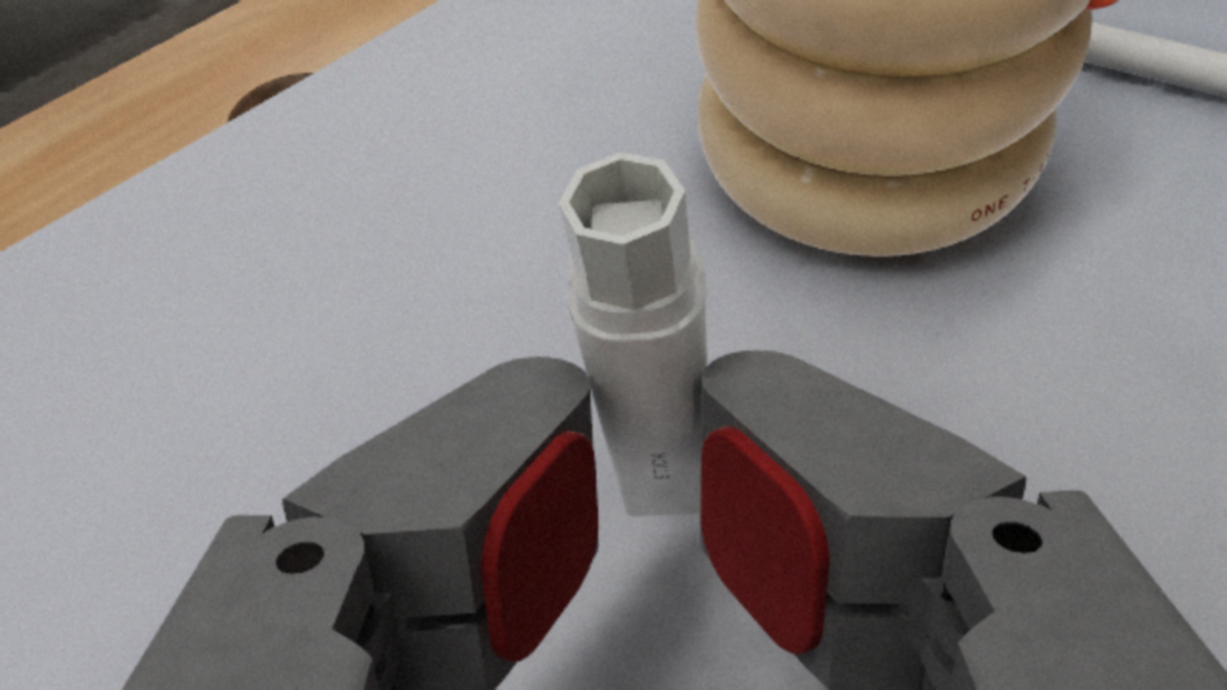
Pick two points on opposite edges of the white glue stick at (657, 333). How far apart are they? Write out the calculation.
Actual size ≈ 2.0 cm
Edge pixels: (579, 341), (705, 329)
Size in pixels = √((705 − 579)² + (341 − 329)²) = 127 px
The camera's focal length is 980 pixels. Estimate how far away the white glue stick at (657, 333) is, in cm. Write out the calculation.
Distance from the camera = focal length × actual size ÷ size in pixels = 980 × 2.0 ÷ 127 = 15.4 cm
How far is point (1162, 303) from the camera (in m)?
0.266
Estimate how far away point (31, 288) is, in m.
0.302
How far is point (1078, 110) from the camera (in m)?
0.314
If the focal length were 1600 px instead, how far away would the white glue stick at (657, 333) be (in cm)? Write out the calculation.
Distance from the camera = focal length × actual size ÷ size in pixels = 1600 × 2.0 ÷ 127 = 25.2 cm
